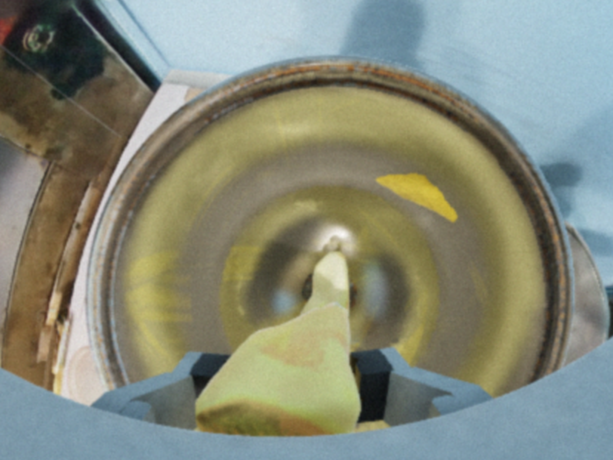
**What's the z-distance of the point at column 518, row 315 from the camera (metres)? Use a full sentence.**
From the viewpoint of this photo, the point at column 518, row 315 is 0.173 metres away.

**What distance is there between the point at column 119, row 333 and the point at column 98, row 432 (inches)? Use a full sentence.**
The point at column 98, row 432 lies at a distance from the point at column 119, row 333 of about 7.2 inches.

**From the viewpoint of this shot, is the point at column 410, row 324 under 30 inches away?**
Yes.

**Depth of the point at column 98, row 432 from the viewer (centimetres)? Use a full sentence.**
The camera is separated from the point at column 98, row 432 by 2.6 centimetres.

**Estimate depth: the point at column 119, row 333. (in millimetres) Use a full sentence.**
Measured from the camera, the point at column 119, row 333 is 167 millimetres away.

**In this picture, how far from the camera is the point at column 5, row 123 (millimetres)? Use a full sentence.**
Seen from the camera, the point at column 5, row 123 lies at a depth of 238 millimetres.

